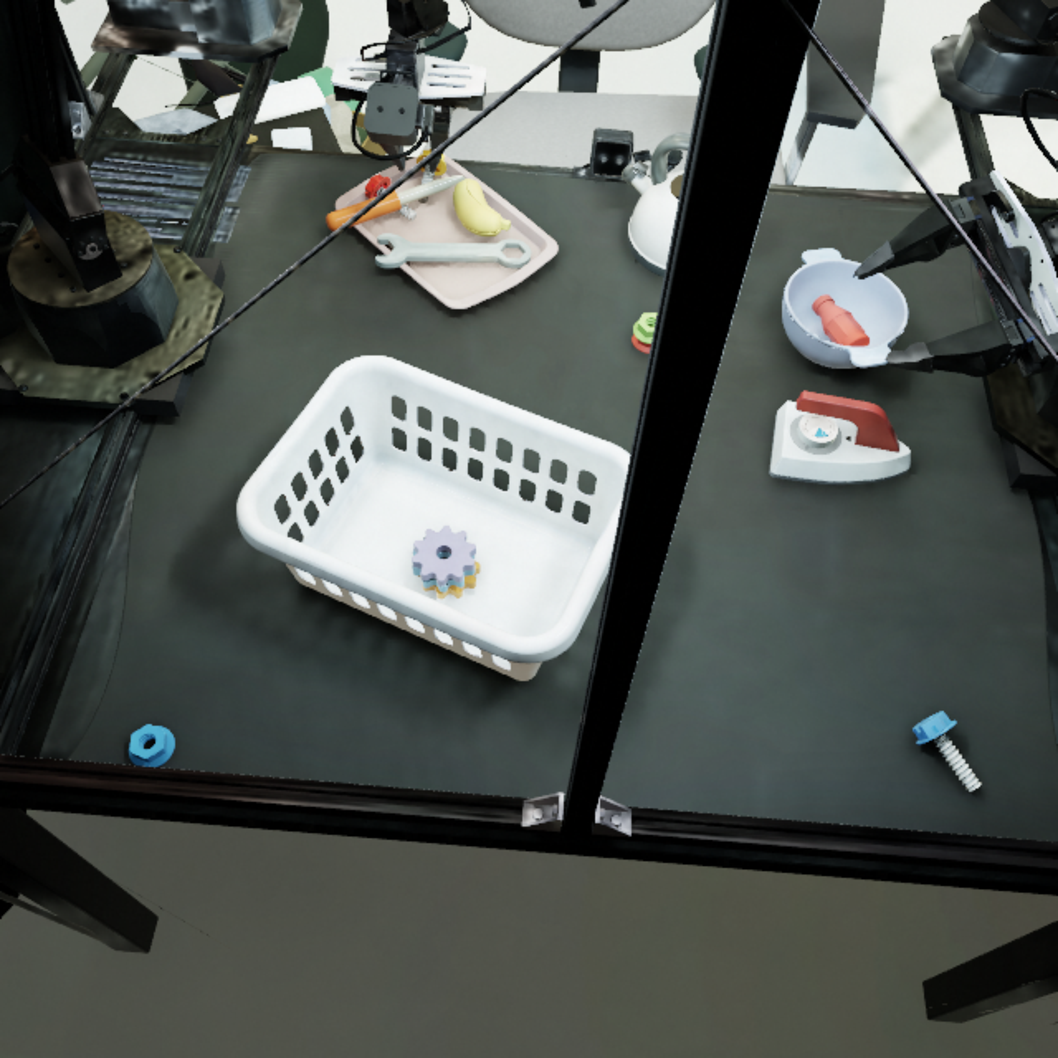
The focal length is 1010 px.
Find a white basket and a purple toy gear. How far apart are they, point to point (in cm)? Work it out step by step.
White basket: pixel (366, 564), depth ≈ 85.7 cm
Purple toy gear: pixel (462, 556), depth ≈ 83.0 cm
Difference in the image plane ≈ 8.3 cm
Depth difference = 85.7 - 83.0 = 2.7 cm
Straight-line distance = √(difference in the image plane² + depth difference²) = √(8.3² + 2.7²) = 8.7 cm
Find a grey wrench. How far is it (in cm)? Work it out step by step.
Position in the image: (460, 253)
Opposite edges: (391, 250), (530, 252)
Span in the image = √((530 - 391)² + (252 - 250)²) = 139 px
True span ≈ 14.4 cm
Distance from the camera = focal length · true span / span in the image = 1010 · 14.4 / 139 = 104.6 cm
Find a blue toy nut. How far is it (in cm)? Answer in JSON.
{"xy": [147, 731], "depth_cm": 76.4}
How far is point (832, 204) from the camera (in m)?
1.132
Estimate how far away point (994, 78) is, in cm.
119.4
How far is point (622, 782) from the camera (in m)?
0.768
